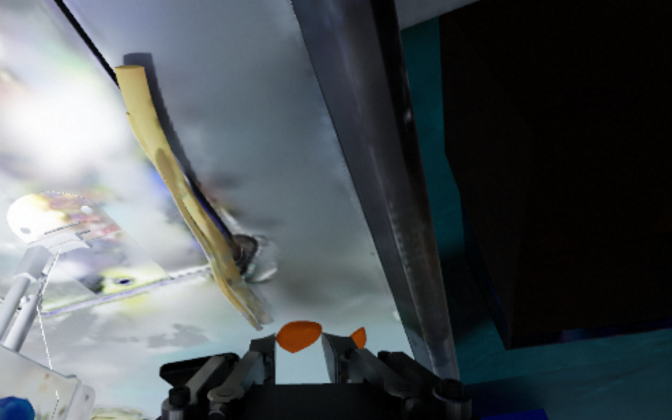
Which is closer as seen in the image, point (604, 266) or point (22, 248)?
point (22, 248)

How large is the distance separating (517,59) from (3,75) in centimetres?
62.1

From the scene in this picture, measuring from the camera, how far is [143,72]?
0.504 ft

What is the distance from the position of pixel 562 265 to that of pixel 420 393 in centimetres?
60.1

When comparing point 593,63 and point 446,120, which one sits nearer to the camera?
point 593,63

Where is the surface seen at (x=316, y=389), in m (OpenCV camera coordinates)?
(-0.008, 0.060, 0.130)

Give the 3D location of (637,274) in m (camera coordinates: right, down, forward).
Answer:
(0.436, 0.097, 0.651)

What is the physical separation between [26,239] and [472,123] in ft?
2.349

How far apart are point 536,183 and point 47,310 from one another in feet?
1.771

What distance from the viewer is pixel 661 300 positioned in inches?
27.45

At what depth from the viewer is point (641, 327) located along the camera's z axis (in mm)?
1204

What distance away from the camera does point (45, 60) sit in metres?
0.147

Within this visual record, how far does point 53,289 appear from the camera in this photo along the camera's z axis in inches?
9.79

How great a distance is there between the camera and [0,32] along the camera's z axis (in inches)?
5.40

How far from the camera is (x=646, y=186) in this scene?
540mm

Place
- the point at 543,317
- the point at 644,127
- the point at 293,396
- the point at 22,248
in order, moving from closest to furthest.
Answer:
1. the point at 293,396
2. the point at 22,248
3. the point at 644,127
4. the point at 543,317

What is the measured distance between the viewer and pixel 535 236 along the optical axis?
59.4cm
